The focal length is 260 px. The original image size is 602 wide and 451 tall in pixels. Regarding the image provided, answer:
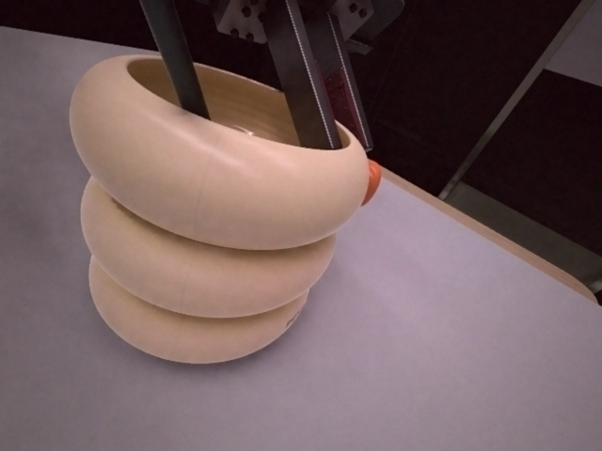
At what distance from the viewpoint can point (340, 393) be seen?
0.401 feet

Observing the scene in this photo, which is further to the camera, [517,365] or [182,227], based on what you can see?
[517,365]

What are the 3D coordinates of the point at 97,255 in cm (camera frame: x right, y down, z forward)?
(-6.3, 0.9, 8.1)

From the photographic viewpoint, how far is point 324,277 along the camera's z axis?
6.99 inches

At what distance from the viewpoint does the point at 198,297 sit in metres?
0.078

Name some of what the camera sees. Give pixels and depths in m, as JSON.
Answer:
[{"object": "thin dark rod", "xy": [177, 46], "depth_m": 0.048}, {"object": "cream stacked ring pot", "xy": [202, 285], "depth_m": 0.077}]

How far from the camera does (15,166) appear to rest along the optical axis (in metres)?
0.172

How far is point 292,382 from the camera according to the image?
120 millimetres

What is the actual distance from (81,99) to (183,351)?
0.276 ft

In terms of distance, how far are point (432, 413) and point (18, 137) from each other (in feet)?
1.066

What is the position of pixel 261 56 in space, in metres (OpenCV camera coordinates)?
(-0.242, -1.022, 1.583)

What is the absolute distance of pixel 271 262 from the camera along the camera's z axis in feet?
0.276

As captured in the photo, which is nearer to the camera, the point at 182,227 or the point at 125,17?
the point at 182,227

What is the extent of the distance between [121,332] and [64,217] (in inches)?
4.03

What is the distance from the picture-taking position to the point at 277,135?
0.488 feet

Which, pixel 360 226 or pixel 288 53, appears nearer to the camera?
pixel 288 53

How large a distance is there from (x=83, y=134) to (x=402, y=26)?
5.203 feet

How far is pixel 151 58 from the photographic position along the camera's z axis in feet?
0.306
